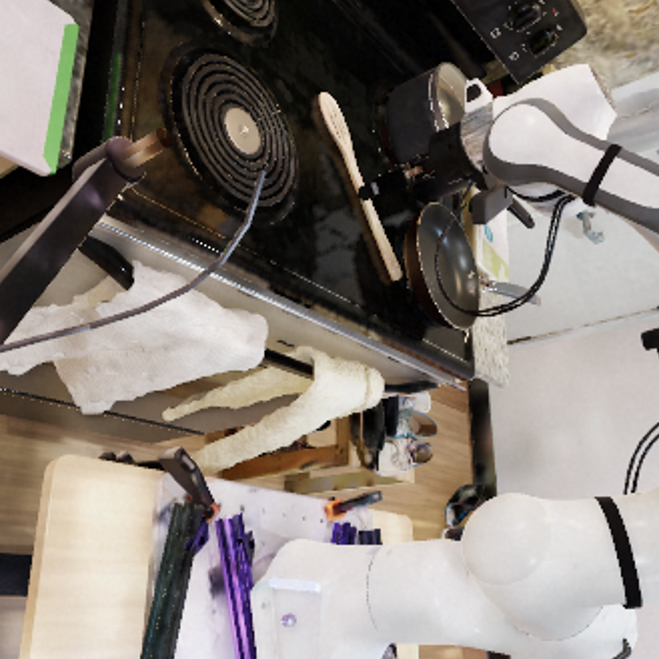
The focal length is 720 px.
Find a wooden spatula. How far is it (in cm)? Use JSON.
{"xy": [339, 135], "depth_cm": 106.5}
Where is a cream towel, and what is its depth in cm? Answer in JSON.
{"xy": [355, 381], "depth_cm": 107.4}
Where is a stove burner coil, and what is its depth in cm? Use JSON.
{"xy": [243, 129], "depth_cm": 88.4}
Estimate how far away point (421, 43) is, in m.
1.335
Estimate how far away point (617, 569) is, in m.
0.647
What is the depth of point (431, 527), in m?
2.781
